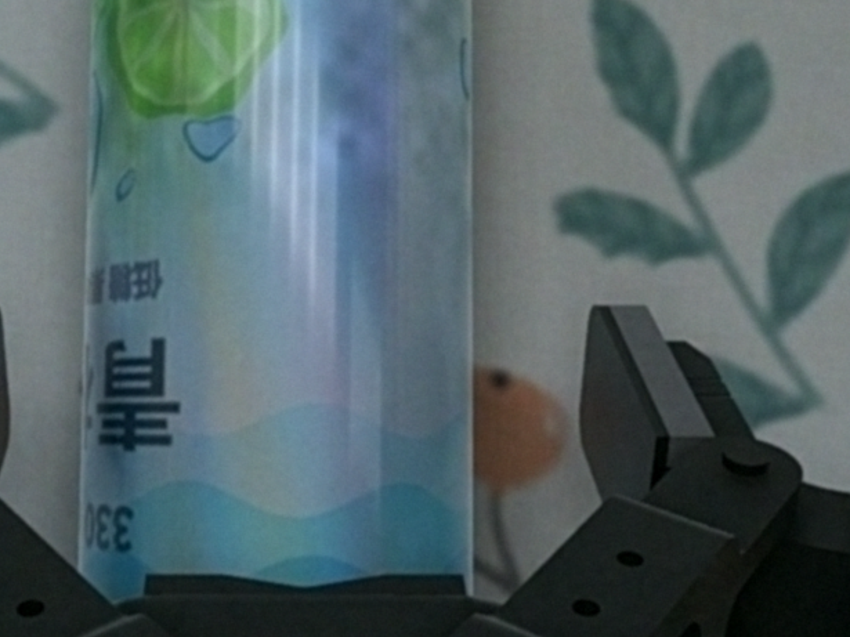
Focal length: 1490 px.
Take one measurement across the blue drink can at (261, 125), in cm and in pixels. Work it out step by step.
Physical size ≈ 5.3 cm
Opposite edges: (89, 125), (470, 125)
Apparent size = 470 - 89 = 381 px
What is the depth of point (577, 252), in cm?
24.5
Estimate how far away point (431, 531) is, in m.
0.19
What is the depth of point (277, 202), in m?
0.19
